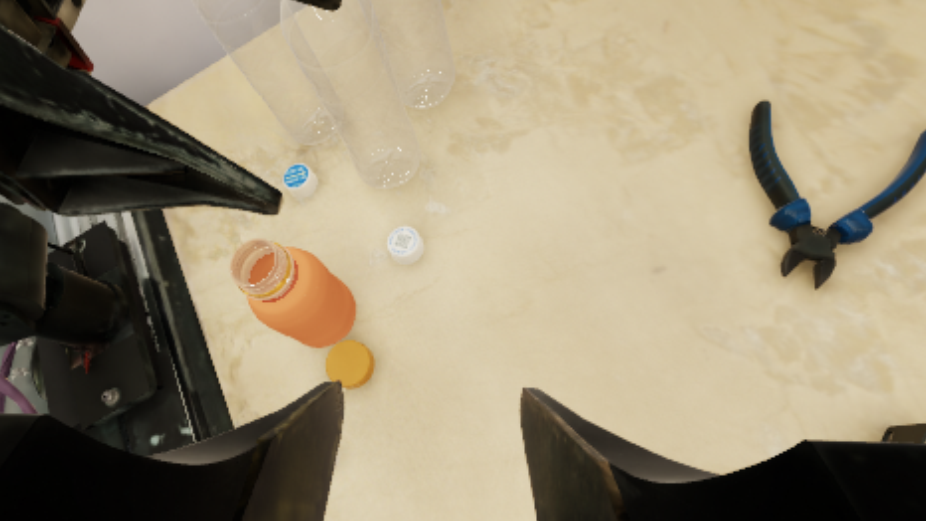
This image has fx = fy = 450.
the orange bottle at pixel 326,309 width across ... 0.060 meters.
